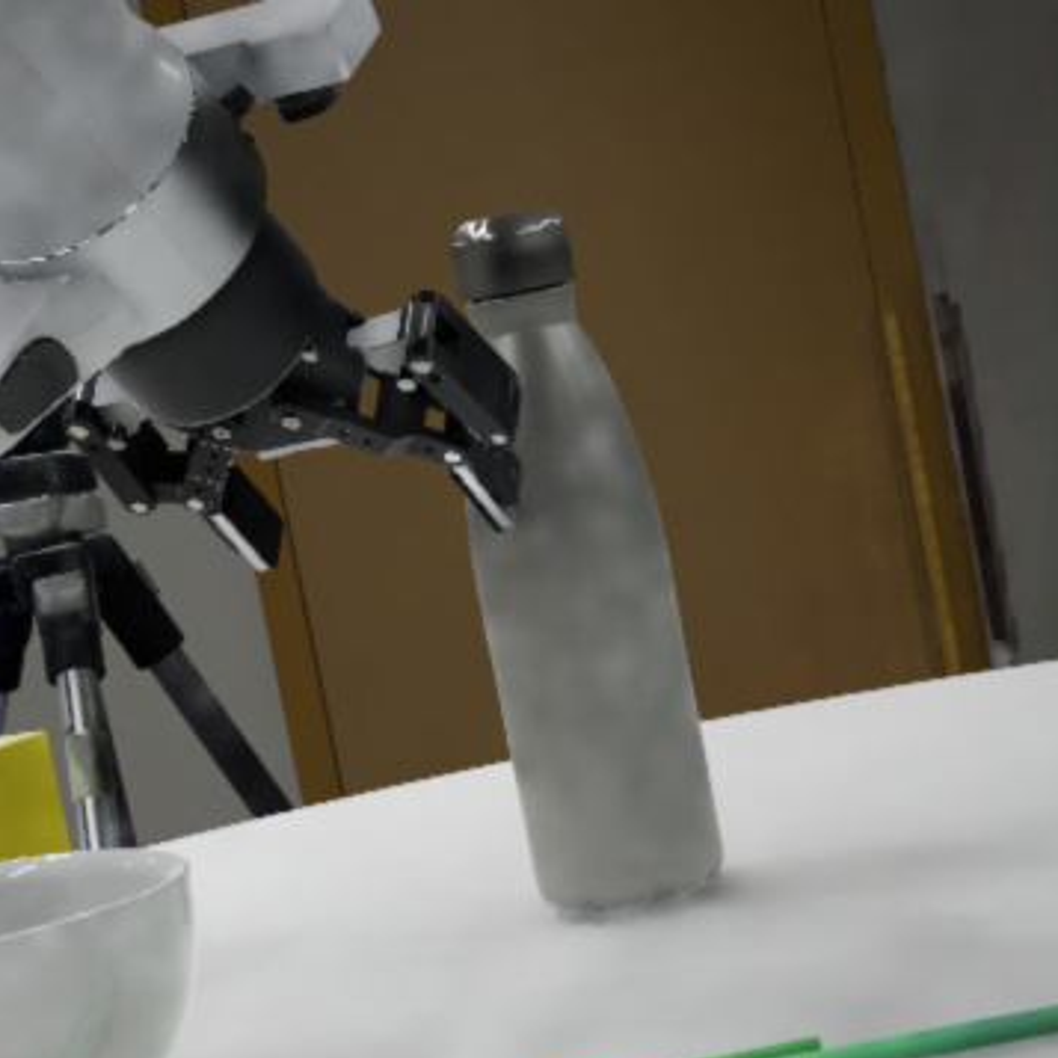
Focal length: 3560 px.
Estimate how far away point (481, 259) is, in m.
1.268
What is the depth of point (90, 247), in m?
1.051
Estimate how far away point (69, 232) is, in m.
1.046
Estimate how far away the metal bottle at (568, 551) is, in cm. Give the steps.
Physical size: about 22.2 cm
Edge pixels: (517, 296), (639, 906)
Size in pixels = sqrt((639 - 517)^2 + (906 - 296)^2) = 622 px
Distance from the camera = focal length * physical size / size in pixels = 3560 * 22.2 / 622 = 127.1 cm
